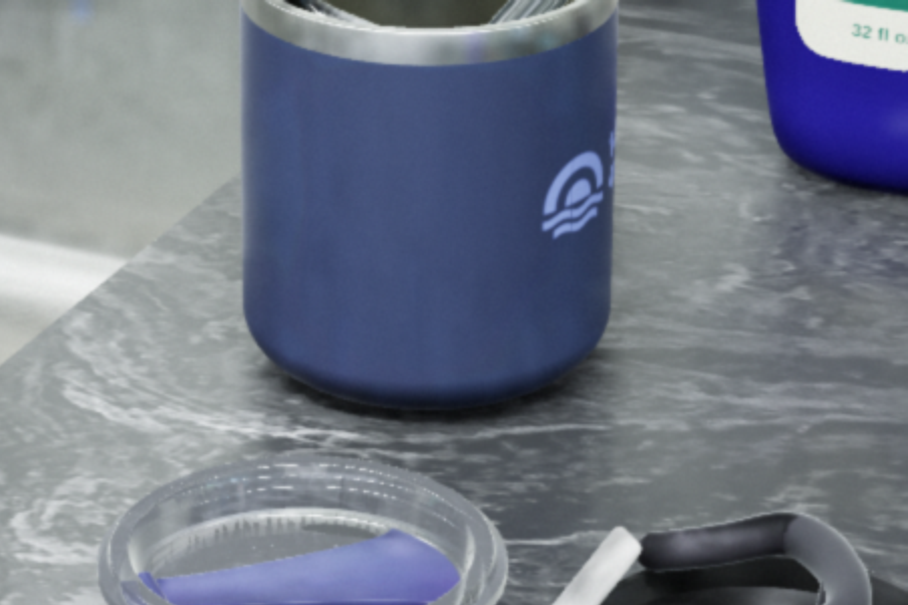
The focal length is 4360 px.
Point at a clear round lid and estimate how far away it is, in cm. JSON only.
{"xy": [306, 541], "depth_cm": 96.3}
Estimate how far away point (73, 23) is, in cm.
138.4
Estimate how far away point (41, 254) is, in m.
1.422
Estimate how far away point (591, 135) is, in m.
1.017
